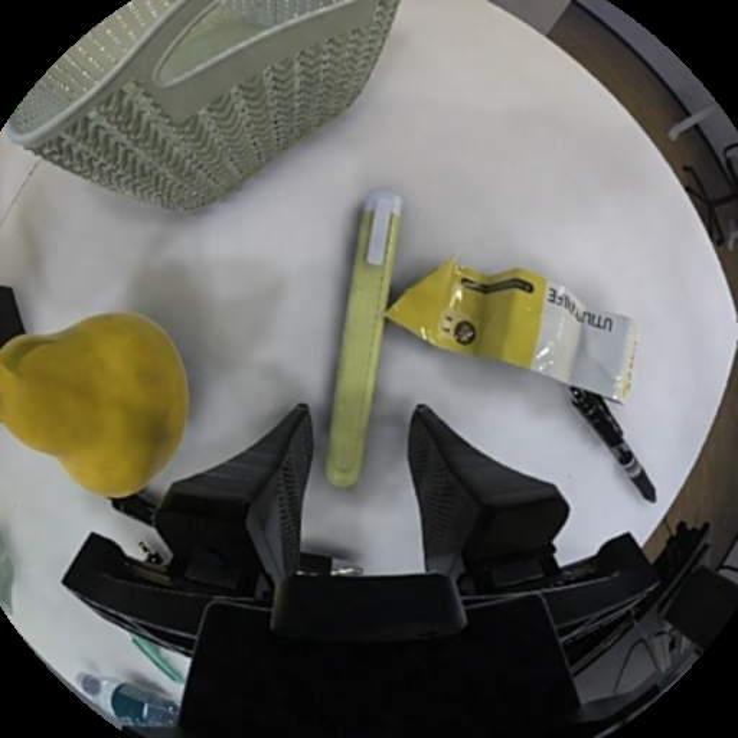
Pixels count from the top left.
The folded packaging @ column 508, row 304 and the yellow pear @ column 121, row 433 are 143 mm apart.
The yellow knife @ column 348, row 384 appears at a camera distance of 116 mm.
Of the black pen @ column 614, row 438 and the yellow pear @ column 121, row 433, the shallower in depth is the yellow pear.
